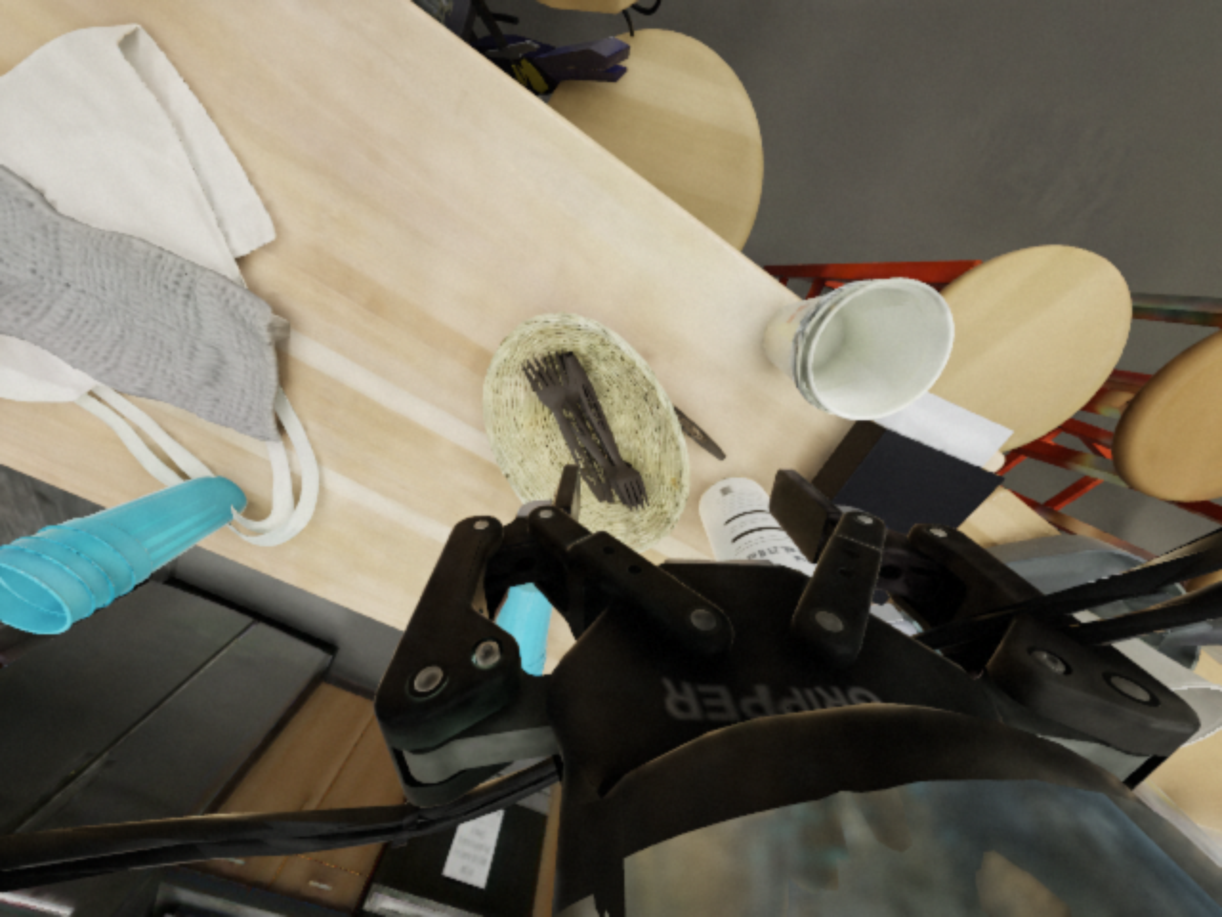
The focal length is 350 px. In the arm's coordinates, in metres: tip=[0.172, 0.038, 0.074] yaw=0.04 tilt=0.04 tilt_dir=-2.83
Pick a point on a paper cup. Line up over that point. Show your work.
Paper cup: pixel (904, 333)
Spot straight below the gripper: (651, 395)
Gap right in the image ~ 0.155 m
Gap up in the image ~ 0.058 m
Image right, in the arm's axes = (cos(yaw), sin(yaw)) = (cos(0.04), sin(0.04)) = (0.999, 0.040)
Image up, in the arm's axes = (-sin(yaw), cos(yaw)) = (-0.040, 0.999)
Move = gap right * image right + gap up * image up = 0.155 * (0.999, 0.040) + 0.058 * (-0.040, 0.999) = (0.153, 0.064) m
Goal = tip + move = (0.172, 0.038) + (0.153, 0.064) = (0.325, 0.102) m
Length of the move = sqrt(0.153**2 + 0.064**2) = 0.166 m
Lined up before the move (within 0.02 m)? 0.166 >= 0.02, so no
